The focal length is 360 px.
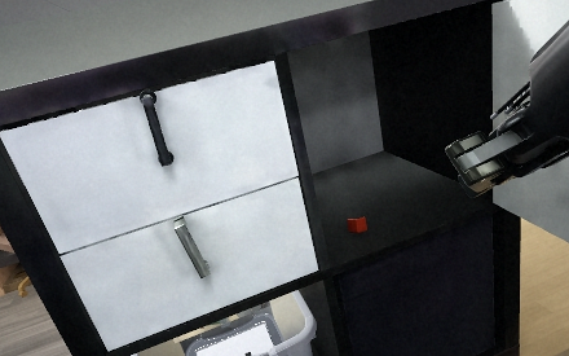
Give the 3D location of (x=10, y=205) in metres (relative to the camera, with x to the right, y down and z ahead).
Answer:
(-0.320, 0.032, 0.414)

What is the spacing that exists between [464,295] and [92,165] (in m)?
0.691

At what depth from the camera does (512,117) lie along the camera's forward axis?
0.669 ft

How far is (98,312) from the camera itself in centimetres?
49.3

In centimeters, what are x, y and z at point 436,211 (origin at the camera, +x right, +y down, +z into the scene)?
(27.4, 6.0, 67.3)

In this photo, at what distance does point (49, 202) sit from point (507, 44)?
0.648 meters

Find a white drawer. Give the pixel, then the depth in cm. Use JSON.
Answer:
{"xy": [219, 241], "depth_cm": 51.7}

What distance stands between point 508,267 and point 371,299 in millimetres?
285

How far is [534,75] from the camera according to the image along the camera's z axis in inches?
7.50

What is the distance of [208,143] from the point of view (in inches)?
18.41

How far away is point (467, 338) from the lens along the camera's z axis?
0.763 m

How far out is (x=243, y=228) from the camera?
52.2 cm

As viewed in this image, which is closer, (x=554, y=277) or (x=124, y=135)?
(x=124, y=135)

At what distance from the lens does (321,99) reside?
900 millimetres

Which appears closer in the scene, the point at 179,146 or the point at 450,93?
the point at 179,146

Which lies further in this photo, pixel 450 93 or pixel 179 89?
pixel 450 93

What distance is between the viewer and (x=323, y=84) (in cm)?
89.1

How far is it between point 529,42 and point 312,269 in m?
0.440
